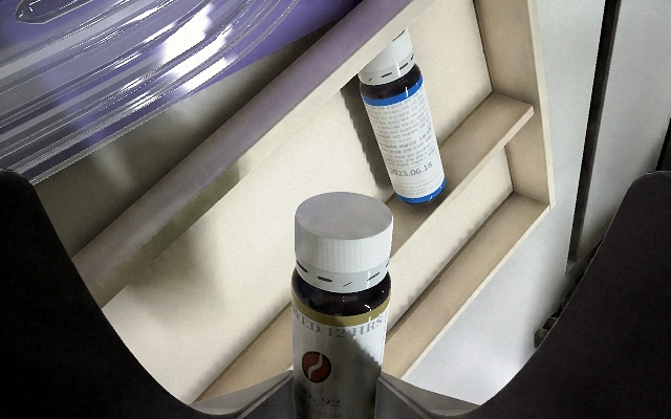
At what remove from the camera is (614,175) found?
1.291 feet

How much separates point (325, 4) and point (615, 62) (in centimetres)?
26.1

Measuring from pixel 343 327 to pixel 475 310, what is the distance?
0.271 m

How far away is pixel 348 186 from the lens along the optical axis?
185mm

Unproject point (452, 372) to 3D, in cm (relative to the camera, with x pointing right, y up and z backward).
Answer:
(10.1, -14.0, -35.3)

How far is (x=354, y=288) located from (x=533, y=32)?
5.97 inches

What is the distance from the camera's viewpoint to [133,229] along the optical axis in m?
0.121

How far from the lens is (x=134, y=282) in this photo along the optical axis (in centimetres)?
14.3

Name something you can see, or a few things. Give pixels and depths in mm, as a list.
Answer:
- white bottle [406, 131]: 158 mm

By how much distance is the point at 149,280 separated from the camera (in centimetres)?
14.6

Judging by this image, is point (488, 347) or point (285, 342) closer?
point (285, 342)

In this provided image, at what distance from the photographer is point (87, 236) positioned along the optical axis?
0.424ft

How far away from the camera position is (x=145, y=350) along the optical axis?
15.7 cm

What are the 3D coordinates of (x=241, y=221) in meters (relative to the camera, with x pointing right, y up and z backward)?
(-0.036, -0.005, -0.158)

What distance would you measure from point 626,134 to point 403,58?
32.9 centimetres

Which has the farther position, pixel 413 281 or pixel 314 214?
pixel 413 281

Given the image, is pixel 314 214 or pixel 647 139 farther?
pixel 647 139

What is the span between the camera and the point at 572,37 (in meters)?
0.251
